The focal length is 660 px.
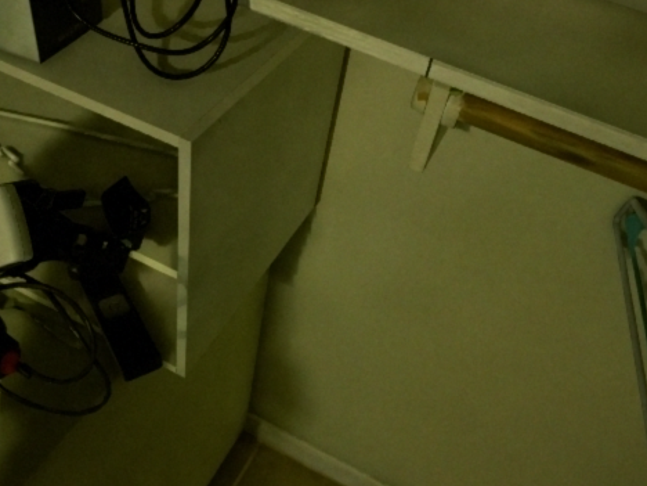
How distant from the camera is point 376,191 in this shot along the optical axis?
107.2 centimetres

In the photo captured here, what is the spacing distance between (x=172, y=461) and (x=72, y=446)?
45.2 cm

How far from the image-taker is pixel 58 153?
83.0 centimetres

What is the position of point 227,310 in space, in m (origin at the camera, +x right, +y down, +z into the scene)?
(-0.131, 0.092, 0.911)

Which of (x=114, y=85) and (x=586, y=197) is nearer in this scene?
(x=114, y=85)

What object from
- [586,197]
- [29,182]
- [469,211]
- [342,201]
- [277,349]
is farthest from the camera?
[277,349]

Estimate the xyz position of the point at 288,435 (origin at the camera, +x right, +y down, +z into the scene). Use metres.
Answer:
(-0.086, 0.467, 1.638)

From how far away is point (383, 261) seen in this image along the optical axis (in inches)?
45.59

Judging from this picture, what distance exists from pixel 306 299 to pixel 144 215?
0.611 metres

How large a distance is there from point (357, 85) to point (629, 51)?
15.81 inches

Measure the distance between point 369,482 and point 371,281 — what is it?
0.636m

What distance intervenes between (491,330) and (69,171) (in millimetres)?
728

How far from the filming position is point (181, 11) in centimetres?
75.6

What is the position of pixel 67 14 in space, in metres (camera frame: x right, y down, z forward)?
(-0.256, -0.228, 0.652)

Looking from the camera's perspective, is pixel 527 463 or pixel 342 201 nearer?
pixel 342 201

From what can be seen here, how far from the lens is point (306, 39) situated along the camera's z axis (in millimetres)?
754

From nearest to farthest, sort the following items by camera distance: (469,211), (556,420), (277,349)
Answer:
(469,211) → (556,420) → (277,349)

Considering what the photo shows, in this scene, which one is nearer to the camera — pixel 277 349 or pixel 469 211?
pixel 469 211

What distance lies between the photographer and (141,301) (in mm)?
919

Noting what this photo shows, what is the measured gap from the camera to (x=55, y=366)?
0.847m

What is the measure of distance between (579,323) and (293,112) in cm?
57.9

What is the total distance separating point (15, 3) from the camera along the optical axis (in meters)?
0.600

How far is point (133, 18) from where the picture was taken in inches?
25.55
